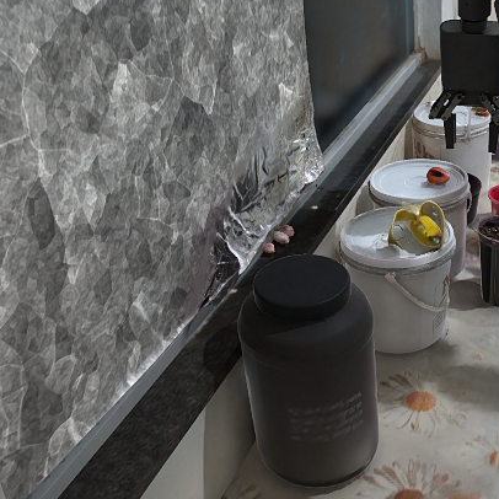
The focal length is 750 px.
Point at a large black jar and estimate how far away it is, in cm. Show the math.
Position in the image: (306, 432)
Endpoints: (248, 392), (376, 380)
Size in pixels = √((376 − 248)² + (392 − 380)²) = 129 px
Actual size ≈ 16.2 cm
Distance from the camera = focal length × actual size ÷ size in pixels = 750 × 16.2 ÷ 129 = 94.2 cm
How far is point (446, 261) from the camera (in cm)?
117.3
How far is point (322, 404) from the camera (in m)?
0.906
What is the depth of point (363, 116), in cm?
160.7
